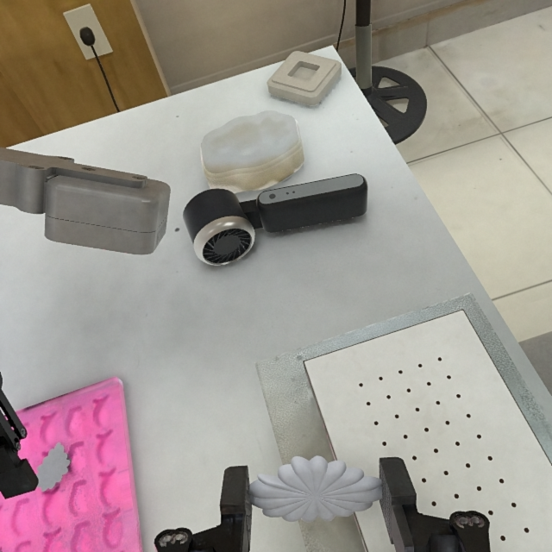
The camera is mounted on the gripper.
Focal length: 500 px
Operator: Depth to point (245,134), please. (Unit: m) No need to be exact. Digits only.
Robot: 0.53
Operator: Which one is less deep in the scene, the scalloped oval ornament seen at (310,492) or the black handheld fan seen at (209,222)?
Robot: scalloped oval ornament
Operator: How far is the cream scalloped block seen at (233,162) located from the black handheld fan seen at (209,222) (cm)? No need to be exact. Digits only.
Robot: 10
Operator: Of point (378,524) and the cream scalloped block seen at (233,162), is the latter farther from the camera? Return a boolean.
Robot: True
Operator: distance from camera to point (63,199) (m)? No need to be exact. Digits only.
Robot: 0.19
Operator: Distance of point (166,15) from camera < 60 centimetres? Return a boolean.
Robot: False
